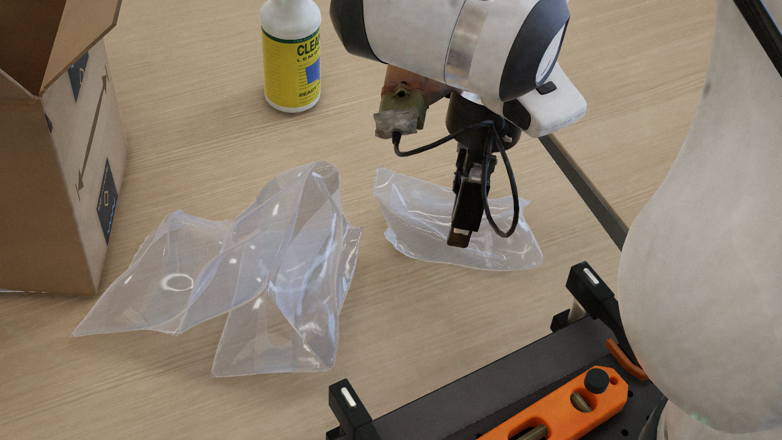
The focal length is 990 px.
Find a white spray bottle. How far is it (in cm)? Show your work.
Pixel: (283, 54)
Endpoints: (262, 56), (319, 56)
Apparent size = 319 - 262 = 57 px
True size ≈ 6.5 cm
Distance from the camera = focal length * true size / apparent size = 990 * 6.5 / 57 = 112.9 cm
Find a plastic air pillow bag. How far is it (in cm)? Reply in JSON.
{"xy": [272, 248], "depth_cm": 88.1}
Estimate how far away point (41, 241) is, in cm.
92.3
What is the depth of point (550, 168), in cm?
114.0
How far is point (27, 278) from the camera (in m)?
0.96
